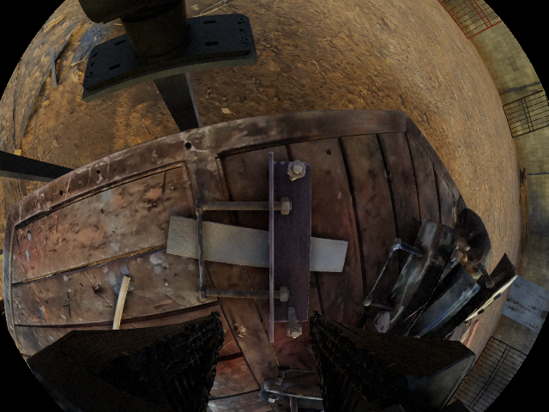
Vertical offset of pixel (80, 200) w.r.t. gripper axis, tool frame. No need to be exact. Tell me briefly.
Roughly 3in up.

Compute the distance along the gripper's forward axis from the finger tips to the thin steel strip located at (256, 250). No need to be exact. Tell me briefly.
Estimated 4in.

If the gripper moves 6in in the direction it points, is it still short of pixel (453, 198), or not? True or false?
True.

need to line up on pixel (226, 373), how much each way
No need to be exact. Answer in a sentence.
Translate 2in to the left and 6in down.

Give the distance from the end effector fingertips to the metal angle bracket located at (284, 298). No need to be exact. Tell me briefly.
approx 3in

State the lateral offset of pixel (80, 200) with respect to the gripper tips. No need to be exact. Answer in a sentence.
My estimate is 8in to the left.

Measured only along the gripper's pointing direction, how far away from the fingertips is pixel (80, 200)? No need to be exact. Tell me briefly.
Close to 2in.

What up/down adjustment of the end effector, in its own frame, centers it on pixel (453, 198)? No need to be exact. Tell me briefly.
Approximately 3in up.

